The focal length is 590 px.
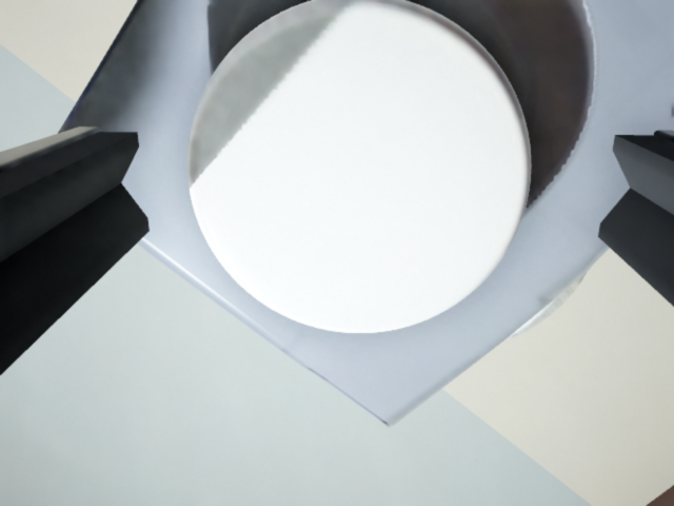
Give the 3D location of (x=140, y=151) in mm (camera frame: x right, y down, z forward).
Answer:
(-47, -25, 143)

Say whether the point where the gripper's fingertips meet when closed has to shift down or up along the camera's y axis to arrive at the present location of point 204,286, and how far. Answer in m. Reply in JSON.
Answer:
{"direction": "down", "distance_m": 0.028}

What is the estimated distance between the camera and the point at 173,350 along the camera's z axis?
1057 millimetres

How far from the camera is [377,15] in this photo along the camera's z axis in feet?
0.35

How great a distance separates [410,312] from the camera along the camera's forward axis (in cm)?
12.8

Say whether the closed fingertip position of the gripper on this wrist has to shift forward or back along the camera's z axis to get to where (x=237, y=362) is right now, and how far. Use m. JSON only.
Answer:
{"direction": "forward", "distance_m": 0.925}

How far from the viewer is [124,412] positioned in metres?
1.11

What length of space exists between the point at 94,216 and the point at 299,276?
4.3 cm

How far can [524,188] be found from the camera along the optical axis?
0.12 m

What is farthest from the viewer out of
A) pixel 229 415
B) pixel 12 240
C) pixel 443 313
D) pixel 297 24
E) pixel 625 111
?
pixel 229 415

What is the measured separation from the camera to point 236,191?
0.398ft

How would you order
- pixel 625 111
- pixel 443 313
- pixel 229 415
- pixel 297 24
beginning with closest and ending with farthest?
1. pixel 297 24
2. pixel 625 111
3. pixel 443 313
4. pixel 229 415

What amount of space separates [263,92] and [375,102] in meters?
0.02

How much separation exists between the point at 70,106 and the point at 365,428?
2.426ft

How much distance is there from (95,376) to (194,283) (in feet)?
3.40

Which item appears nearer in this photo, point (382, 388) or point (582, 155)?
point (582, 155)

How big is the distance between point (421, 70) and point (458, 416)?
1.03m

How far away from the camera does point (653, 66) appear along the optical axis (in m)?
0.13

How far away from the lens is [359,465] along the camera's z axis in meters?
1.12

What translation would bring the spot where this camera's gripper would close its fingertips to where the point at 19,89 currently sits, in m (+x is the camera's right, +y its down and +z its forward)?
(-0.496, -0.233, 0.781)

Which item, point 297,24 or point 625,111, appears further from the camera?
point 625,111

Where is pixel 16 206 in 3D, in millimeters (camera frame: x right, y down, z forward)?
(-40, -6, 74)

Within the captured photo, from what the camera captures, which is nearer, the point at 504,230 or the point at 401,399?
the point at 504,230

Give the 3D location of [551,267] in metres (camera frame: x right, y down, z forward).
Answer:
(0.052, 0.003, 0.144)

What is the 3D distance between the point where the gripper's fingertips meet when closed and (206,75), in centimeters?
4.2

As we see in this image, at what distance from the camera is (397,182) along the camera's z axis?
4.64 inches

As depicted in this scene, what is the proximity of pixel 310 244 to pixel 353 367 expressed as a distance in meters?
0.05
